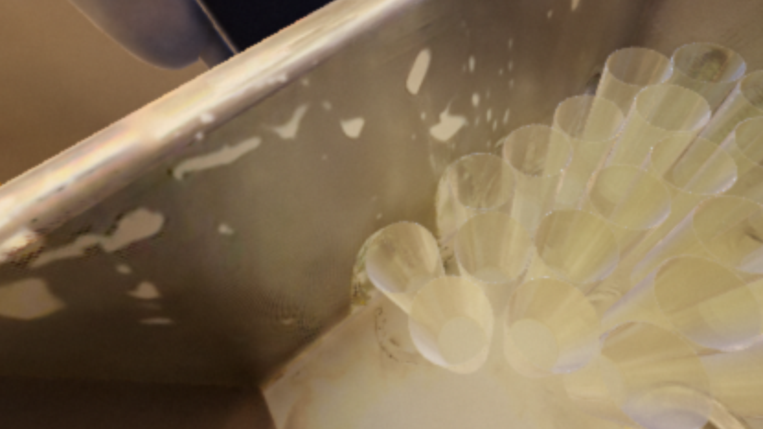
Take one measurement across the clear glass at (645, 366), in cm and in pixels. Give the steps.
Physical span ≈ 6.8 cm
Endpoints: (627, 426), (658, 324)
Span in the image = √((658 − 627)² + (426 − 324)²) = 107 px
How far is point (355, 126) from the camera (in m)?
0.225
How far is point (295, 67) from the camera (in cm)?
17.4
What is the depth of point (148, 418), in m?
0.235
